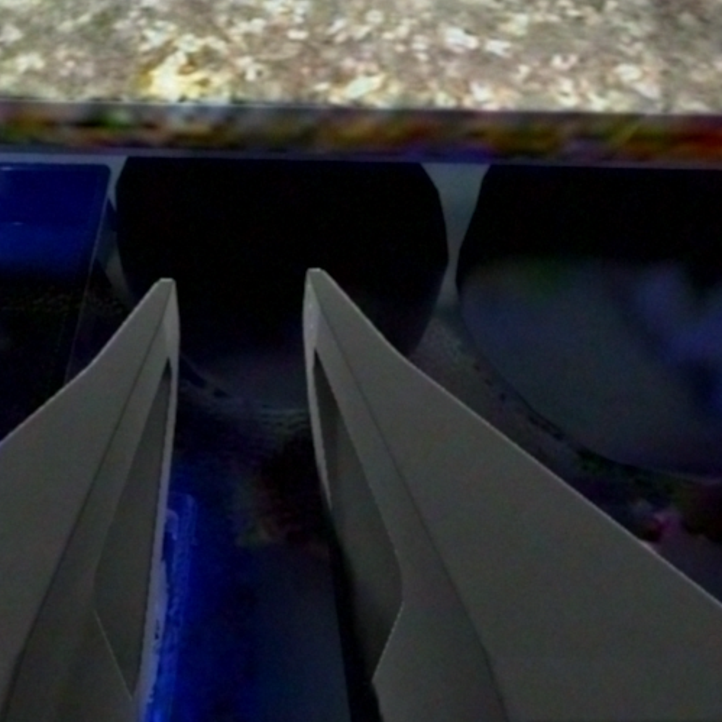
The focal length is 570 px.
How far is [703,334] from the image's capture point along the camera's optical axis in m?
0.671

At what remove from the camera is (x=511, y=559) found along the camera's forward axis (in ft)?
0.177

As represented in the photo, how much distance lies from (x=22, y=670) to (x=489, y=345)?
0.777 meters

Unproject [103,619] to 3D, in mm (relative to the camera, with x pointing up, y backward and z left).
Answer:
(-37, -91, 40)

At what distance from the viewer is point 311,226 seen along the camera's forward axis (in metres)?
0.594

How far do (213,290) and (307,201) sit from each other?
13.8 centimetres

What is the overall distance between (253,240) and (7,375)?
0.511 metres

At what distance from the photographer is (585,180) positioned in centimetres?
65.9

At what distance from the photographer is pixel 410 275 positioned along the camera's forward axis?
0.668 m

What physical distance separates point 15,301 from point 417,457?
975 mm

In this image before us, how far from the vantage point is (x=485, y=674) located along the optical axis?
47mm

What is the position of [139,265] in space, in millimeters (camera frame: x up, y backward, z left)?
(114, -615, 256)

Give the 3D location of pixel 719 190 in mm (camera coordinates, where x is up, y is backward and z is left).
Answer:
(187, -640, -345)

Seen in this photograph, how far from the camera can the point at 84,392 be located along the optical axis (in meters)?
0.070

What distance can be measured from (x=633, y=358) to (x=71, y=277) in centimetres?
78.2

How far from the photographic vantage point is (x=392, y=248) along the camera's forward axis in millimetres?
638

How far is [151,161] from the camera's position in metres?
0.583

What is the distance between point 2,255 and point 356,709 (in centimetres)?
100.9
